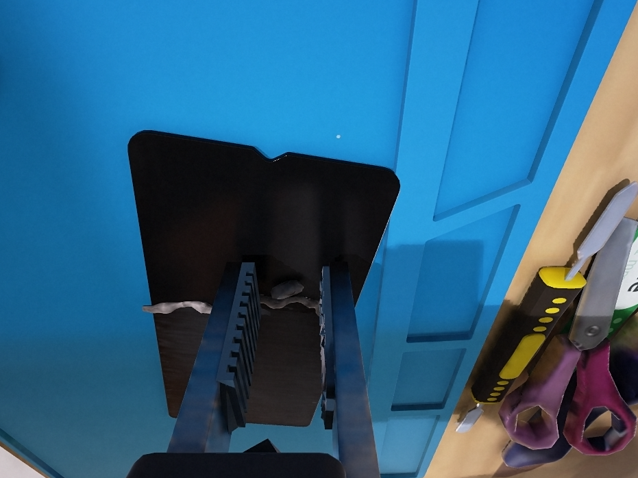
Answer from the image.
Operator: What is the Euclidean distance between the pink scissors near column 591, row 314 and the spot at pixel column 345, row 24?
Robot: about 13.9 cm
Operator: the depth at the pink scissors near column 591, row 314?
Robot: about 14.3 cm
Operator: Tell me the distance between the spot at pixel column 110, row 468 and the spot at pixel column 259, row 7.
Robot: about 29.5 cm
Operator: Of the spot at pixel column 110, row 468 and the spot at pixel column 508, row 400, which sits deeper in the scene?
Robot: the spot at pixel column 110, row 468
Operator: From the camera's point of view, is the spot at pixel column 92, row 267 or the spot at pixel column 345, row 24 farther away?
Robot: the spot at pixel column 92, row 267
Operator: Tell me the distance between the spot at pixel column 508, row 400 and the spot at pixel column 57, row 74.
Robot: about 21.4 cm
